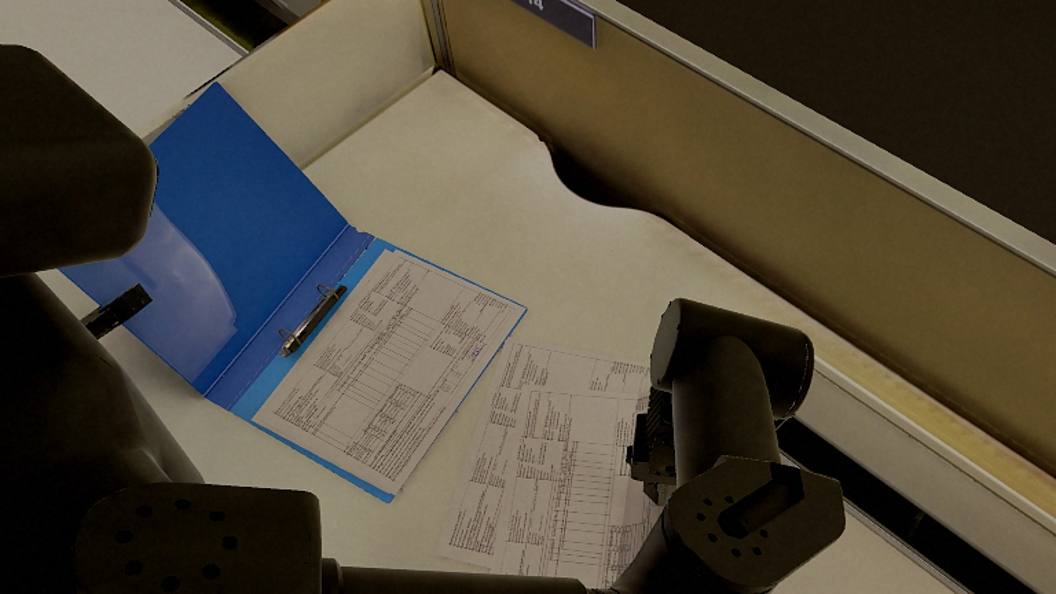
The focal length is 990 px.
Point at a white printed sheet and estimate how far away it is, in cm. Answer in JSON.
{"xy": [362, 286], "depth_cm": 132.9}
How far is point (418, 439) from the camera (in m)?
1.191
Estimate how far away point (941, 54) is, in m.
2.529
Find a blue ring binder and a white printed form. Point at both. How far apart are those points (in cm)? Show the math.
Blue ring binder: at (242, 231), depth ~ 128.7 cm
White printed form: at (385, 415), depth ~ 121.2 cm
Offset across the image ~ 30.4 cm
Depth offset = 128.7 - 121.2 = 7.5 cm
Total distance = sqrt(offset across the image**2 + depth offset**2) = sqrt(30.4**2 + 7.5**2) = 31.3 cm
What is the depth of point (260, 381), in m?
1.258
